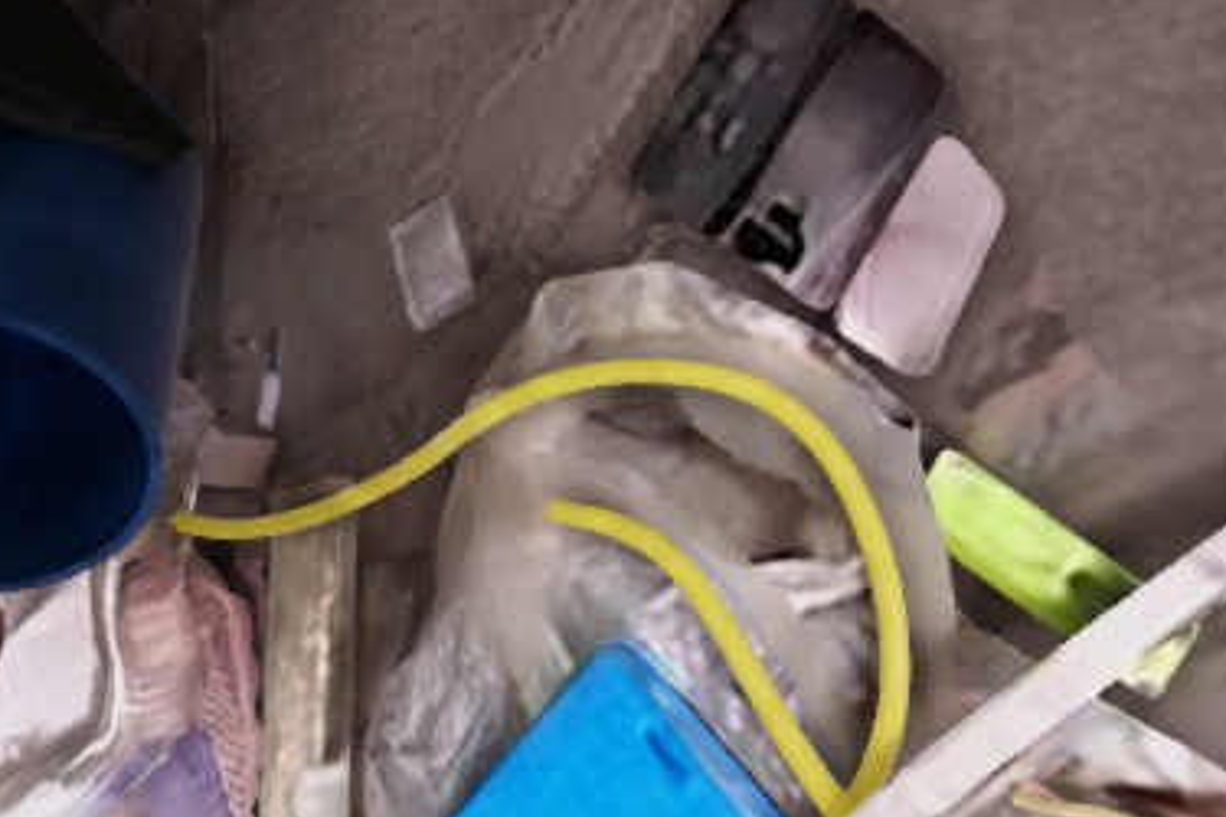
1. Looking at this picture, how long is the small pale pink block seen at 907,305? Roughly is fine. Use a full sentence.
The estimated length of the small pale pink block seen at 907,305 is 2 inches.
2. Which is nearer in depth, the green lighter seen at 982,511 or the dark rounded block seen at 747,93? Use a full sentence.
Of the two, the green lighter seen at 982,511 and the dark rounded block seen at 747,93, the one nearest the camera is the green lighter.
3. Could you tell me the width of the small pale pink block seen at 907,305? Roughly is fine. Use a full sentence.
The small pale pink block seen at 907,305 is roughly 1 inch across.
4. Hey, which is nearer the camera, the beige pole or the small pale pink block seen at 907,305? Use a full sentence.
Between the beige pole and the small pale pink block seen at 907,305, the one that comes first in depth is the small pale pink block.
